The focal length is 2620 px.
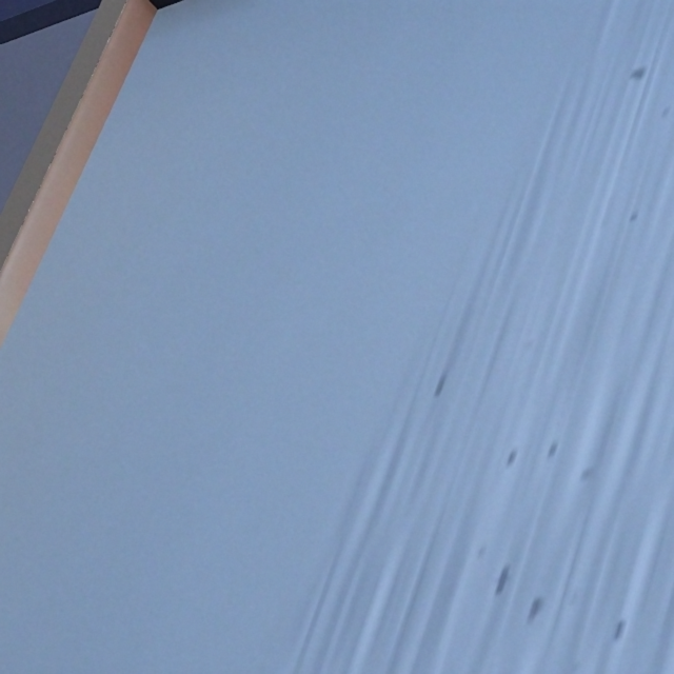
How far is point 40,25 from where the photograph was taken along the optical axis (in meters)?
0.724

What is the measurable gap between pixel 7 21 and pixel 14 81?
0.113ft

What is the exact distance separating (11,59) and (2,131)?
0.033 metres

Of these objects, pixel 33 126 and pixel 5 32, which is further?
pixel 5 32

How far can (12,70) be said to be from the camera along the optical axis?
71.8cm

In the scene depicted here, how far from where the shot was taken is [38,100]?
69.5 cm

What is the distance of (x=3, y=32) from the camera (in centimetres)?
73.7

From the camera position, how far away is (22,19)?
2.410ft

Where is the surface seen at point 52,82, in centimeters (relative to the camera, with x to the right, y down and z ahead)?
(-7.6, -6.8, 69.7)

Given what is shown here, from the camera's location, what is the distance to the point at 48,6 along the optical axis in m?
0.728

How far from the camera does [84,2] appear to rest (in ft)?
2.346

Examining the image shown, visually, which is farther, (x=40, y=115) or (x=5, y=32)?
(x=5, y=32)

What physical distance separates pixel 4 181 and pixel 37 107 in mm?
26

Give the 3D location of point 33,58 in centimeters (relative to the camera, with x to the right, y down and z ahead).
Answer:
(-8.3, -7.6, 71.4)

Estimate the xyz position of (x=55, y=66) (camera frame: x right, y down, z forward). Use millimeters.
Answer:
(-75, -72, 702)

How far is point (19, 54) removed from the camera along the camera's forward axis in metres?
0.721

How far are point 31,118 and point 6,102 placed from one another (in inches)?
0.73

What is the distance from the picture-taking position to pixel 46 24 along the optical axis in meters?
0.722

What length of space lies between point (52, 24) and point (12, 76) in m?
0.019

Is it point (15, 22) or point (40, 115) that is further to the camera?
point (15, 22)

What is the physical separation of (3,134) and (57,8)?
0.048 meters
